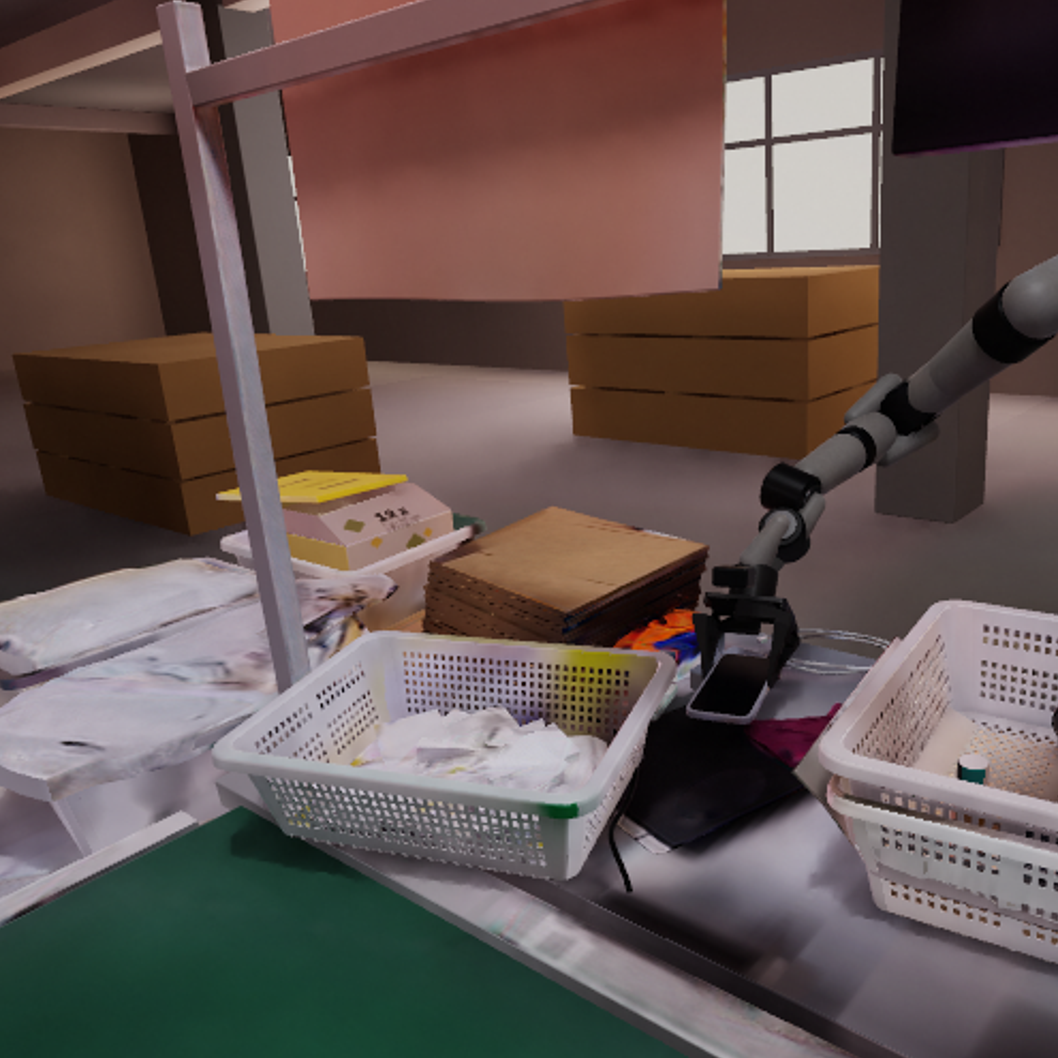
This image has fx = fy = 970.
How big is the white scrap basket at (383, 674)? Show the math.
Real span ≈ 41.1 cm
Opposite edges: (224, 735), (634, 767)
Span in pixels = √((634 - 224)² + (767 - 735)²) = 411 px
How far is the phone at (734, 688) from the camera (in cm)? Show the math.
Real span ≈ 7.9 cm
Opposite edges: (701, 685), (767, 692)
Span in pixels = √((767 - 701)² + (692 - 685)²) = 66 px
Depth = focal length · real span / span in pixels = 970 · 7.9 / 66 = 116.1 cm
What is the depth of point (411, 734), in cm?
107.0
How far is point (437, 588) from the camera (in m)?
1.389
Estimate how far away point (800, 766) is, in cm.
80.1
